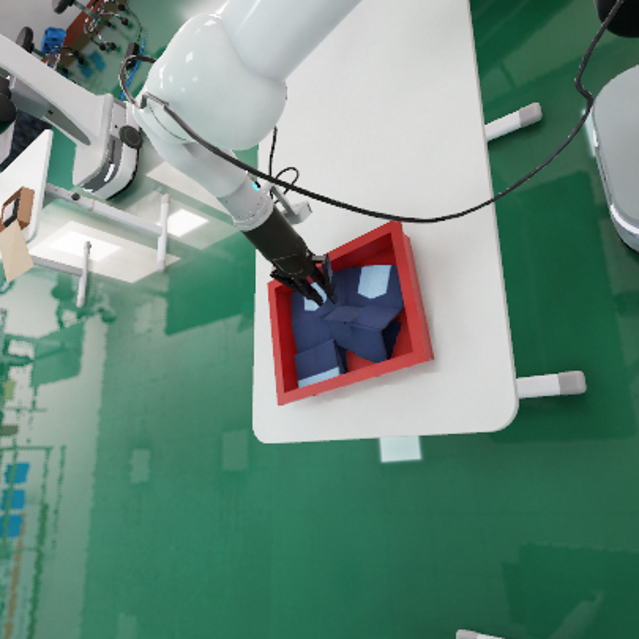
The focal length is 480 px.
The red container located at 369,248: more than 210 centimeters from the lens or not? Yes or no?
no
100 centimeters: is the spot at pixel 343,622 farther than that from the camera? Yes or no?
yes
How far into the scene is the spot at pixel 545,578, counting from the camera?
129 centimeters
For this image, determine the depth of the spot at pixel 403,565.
156 centimeters
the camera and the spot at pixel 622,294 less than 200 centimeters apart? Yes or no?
yes
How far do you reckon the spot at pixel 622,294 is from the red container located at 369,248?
84 centimeters
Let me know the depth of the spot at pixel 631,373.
125 centimeters
